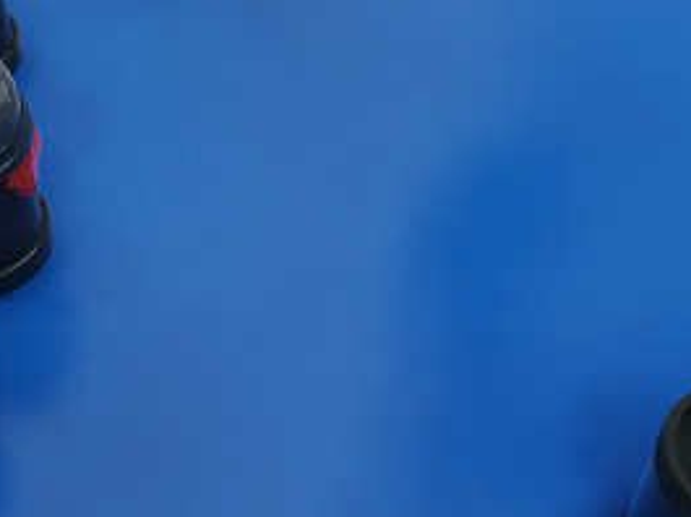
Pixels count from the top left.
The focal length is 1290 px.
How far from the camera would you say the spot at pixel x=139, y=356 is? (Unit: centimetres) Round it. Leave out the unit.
34
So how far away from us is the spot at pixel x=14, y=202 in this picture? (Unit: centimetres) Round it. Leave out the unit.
33
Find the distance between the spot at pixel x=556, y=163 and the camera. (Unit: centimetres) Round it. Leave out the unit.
38
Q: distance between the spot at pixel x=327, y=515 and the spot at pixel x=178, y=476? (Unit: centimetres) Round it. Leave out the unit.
4
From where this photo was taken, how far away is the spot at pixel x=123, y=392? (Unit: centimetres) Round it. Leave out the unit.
33
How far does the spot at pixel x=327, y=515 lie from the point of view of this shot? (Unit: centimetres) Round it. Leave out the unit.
31
